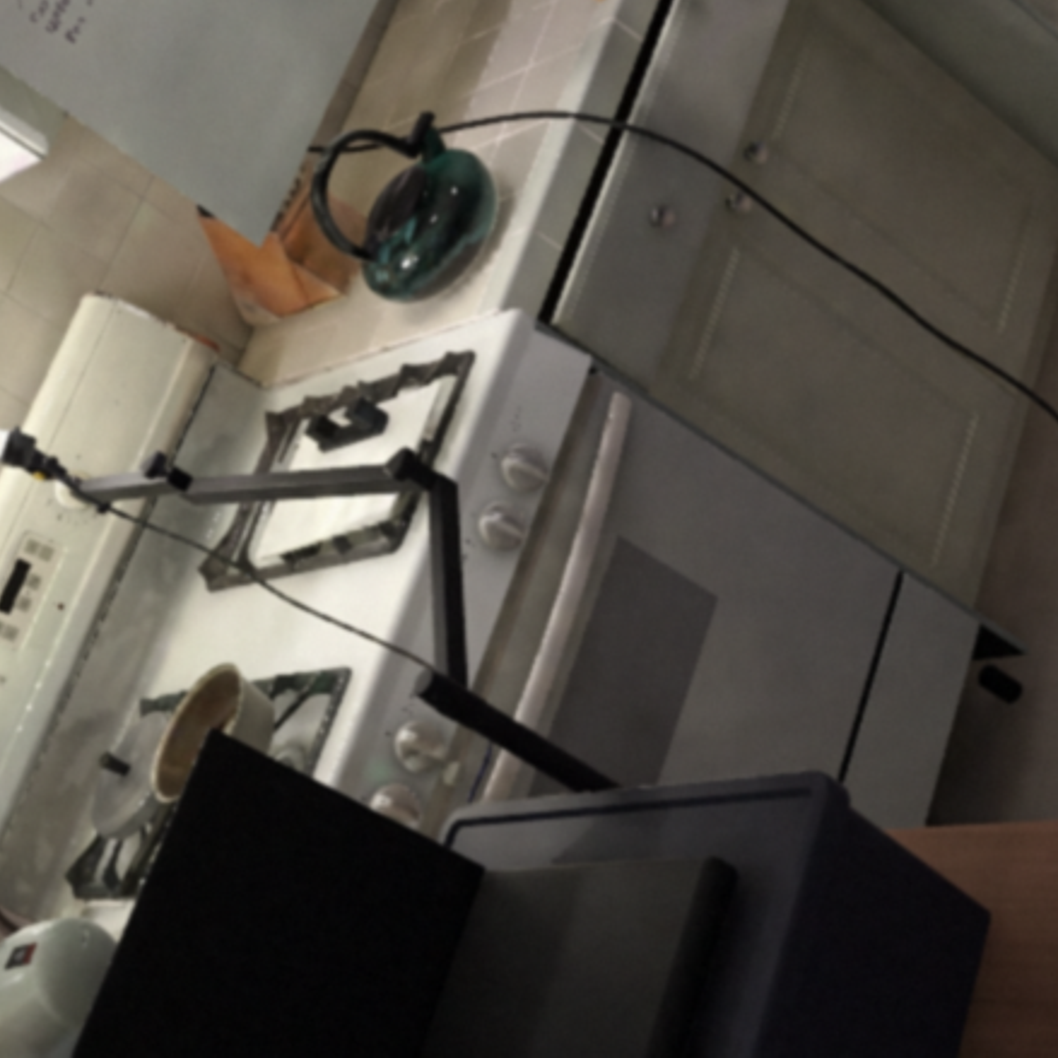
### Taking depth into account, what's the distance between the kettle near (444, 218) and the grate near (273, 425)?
1.3 ft

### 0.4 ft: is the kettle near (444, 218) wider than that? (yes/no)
yes

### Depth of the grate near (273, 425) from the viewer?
10.2 ft

